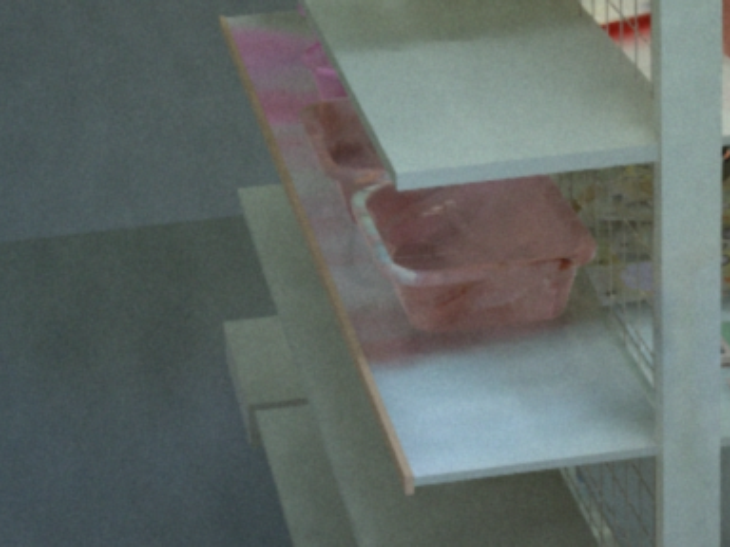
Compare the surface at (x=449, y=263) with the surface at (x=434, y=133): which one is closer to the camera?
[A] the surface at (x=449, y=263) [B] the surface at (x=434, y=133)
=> B
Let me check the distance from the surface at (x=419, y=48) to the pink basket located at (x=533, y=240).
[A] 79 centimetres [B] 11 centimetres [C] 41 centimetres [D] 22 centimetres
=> C
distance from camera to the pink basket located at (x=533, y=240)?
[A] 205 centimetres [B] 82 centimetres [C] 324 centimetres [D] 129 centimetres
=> C
